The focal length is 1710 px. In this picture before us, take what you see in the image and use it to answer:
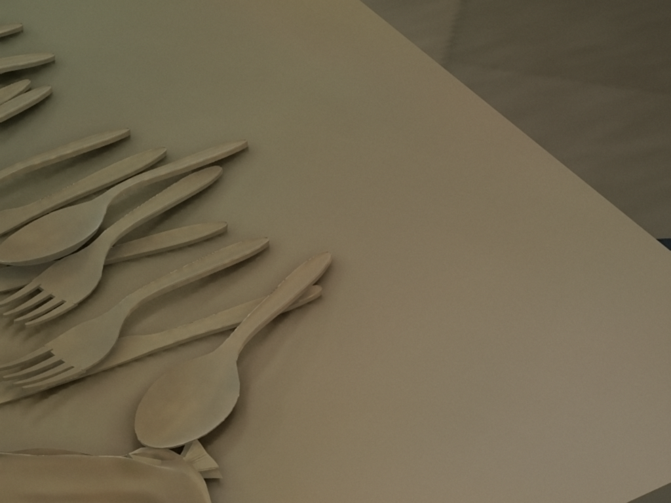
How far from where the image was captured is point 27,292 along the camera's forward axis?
0.728m

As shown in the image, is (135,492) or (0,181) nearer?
(135,492)

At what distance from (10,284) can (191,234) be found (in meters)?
0.085

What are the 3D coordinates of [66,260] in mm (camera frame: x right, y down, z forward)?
(-117, 4, 745)

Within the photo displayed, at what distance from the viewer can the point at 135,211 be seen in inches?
30.19

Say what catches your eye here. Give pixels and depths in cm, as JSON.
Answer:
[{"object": "beige fork", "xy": [69, 350], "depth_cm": 70.1}, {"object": "beige knife", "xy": [35, 209], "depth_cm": 77.9}, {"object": "beige spoon", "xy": [209, 379], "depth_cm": 68.8}]

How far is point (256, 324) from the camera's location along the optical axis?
70.6 cm

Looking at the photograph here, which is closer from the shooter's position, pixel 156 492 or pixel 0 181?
pixel 156 492

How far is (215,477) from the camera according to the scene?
0.649 m

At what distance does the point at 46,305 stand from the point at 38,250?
4.1 centimetres

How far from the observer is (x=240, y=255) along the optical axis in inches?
29.61

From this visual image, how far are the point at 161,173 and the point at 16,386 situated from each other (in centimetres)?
15.4

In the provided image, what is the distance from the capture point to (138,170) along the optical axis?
0.809 metres

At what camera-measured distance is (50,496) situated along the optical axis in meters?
0.593

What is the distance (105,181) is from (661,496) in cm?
29.8

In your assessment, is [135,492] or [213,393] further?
[213,393]

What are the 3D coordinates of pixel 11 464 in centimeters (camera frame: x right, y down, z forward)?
(-11.4, 7.5, 60.1)

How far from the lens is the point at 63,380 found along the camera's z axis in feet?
2.239
